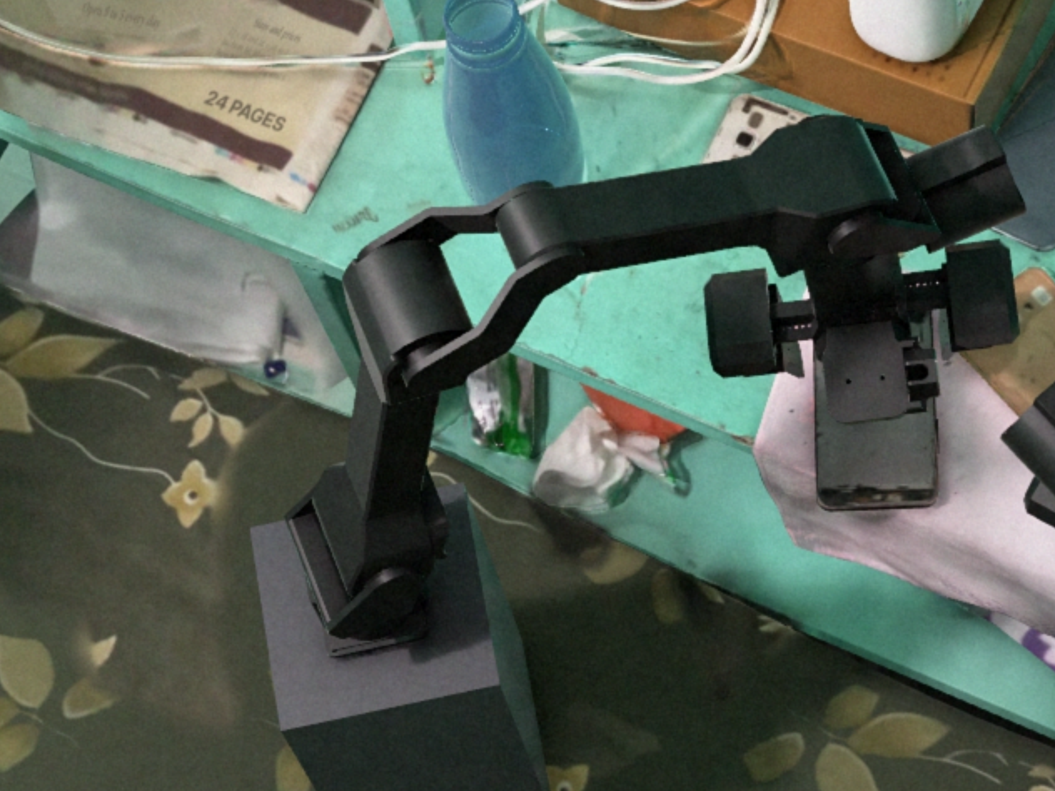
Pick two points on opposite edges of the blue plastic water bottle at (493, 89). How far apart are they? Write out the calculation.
Real size ~ 7.6 cm
Endpoints: (442, 101), (560, 74)
Size in the image = sqrt((560 - 442)**2 + (101 - 74)**2) = 121 px
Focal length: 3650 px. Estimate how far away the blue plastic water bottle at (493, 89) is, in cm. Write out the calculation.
Distance from the camera = focal length * real size / size in the image = 3650 * 7.6 / 121 = 229.3 cm
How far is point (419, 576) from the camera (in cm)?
219.3
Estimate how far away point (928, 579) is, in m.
2.389
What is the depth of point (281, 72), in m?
2.472
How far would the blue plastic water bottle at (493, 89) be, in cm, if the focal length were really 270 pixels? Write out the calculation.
Distance from the camera = focal length * real size / size in the image = 270 * 7.6 / 121 = 17.0 cm
